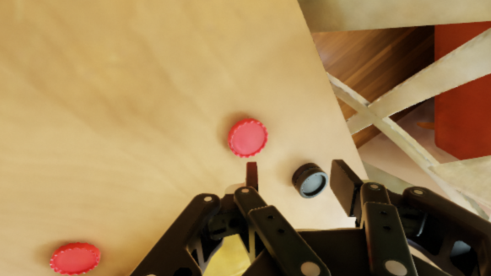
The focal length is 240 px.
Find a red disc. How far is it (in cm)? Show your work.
Position in the image: (250, 136)
Edge pixels: (233, 152), (262, 123)
Apparent span = √((262 − 233)² + (152 − 123)²) = 41 px
Physical span ≈ 3.1 cm
Distance = focal length × physical span ÷ apparent span = 240 × 3.1 ÷ 41 = 18.1 cm
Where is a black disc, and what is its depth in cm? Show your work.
Position in the image: (315, 176)
Edge pixels: (300, 194), (323, 171)
Apparent span = √((323 − 300)² + (194 − 171)²) = 33 px
Physical span ≈ 3.1 cm
Distance = focal length × physical span ÷ apparent span = 240 × 3.1 ÷ 33 = 22.5 cm
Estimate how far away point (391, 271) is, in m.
0.068
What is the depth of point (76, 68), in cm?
12.7
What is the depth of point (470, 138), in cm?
95.6
